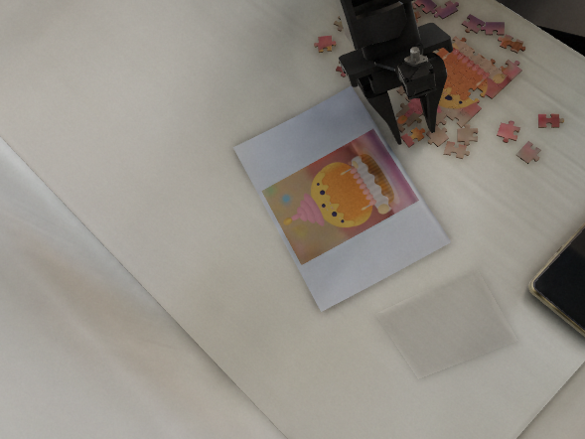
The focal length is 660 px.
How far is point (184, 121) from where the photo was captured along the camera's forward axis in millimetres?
762

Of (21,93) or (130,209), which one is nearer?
(130,209)

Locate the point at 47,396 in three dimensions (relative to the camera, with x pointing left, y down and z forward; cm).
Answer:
(10.6, 7.7, 28.1)

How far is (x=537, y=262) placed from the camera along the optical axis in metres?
0.65

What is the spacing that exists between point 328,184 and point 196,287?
0.18 metres

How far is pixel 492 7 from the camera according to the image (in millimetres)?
740

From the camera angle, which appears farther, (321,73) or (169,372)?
(321,73)

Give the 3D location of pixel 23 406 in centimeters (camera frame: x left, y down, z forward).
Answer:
(10.6, 7.4, 25.5)

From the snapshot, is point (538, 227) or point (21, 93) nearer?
point (538, 227)

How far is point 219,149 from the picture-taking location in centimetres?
74.4

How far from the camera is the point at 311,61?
758mm

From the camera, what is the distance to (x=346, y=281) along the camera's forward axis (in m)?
0.67

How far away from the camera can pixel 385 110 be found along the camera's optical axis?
25.73 inches

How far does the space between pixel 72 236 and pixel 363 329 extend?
30.0 cm

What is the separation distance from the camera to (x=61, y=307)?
0.41 meters

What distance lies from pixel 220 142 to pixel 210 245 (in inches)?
4.79

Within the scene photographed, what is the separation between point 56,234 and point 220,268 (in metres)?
0.19
